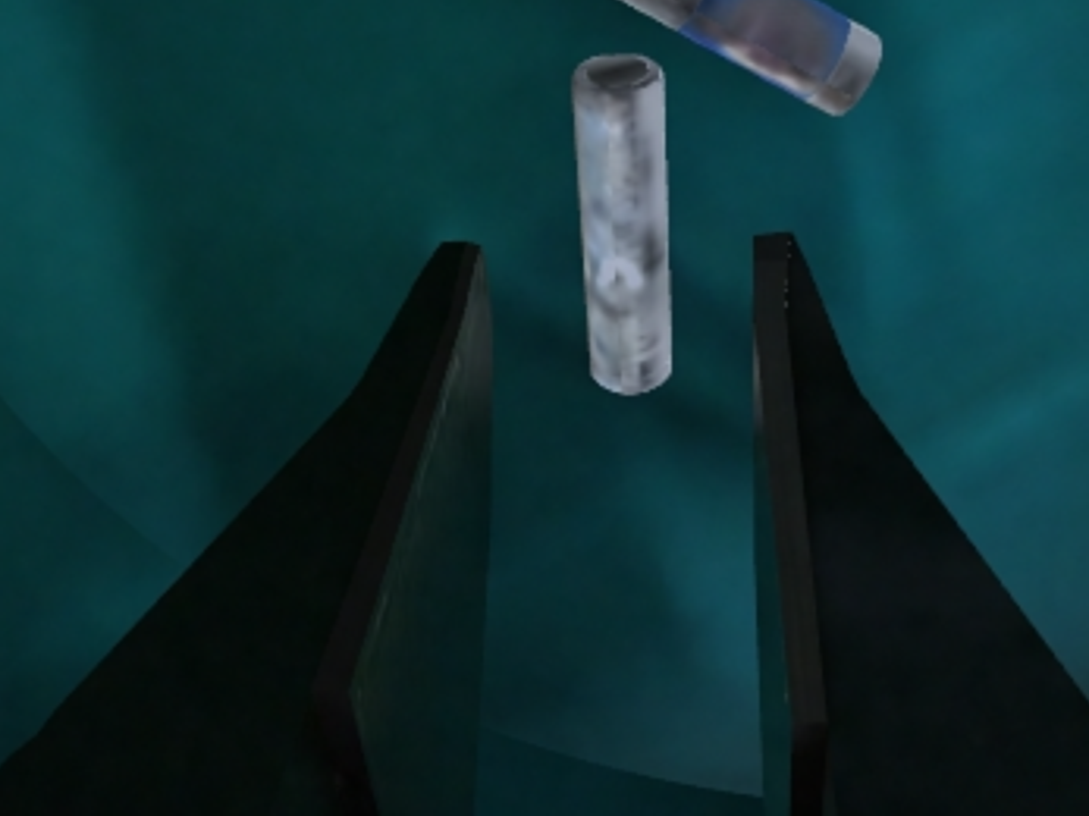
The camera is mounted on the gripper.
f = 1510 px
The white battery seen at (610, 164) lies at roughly 17 cm from the camera.
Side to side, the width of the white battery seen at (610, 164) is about 1 cm.
